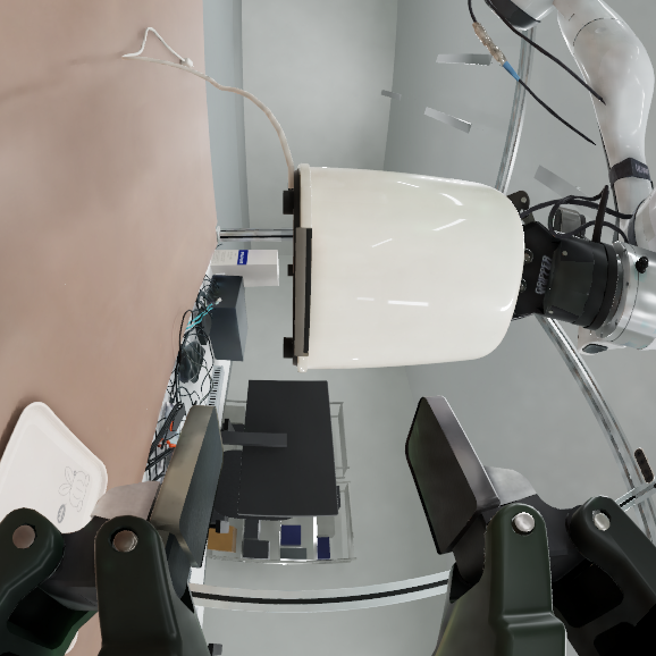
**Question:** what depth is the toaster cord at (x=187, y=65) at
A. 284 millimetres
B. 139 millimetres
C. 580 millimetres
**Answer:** C

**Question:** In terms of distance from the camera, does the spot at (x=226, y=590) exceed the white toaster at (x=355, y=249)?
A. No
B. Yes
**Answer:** B

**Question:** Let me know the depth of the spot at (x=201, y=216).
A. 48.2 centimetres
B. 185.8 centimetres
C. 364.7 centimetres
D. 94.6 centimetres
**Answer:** D

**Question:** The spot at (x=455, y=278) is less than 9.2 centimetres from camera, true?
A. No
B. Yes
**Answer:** A

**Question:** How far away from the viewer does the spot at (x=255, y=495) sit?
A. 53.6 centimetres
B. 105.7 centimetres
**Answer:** B

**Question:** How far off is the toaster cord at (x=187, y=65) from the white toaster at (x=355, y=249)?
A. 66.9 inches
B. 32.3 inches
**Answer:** B

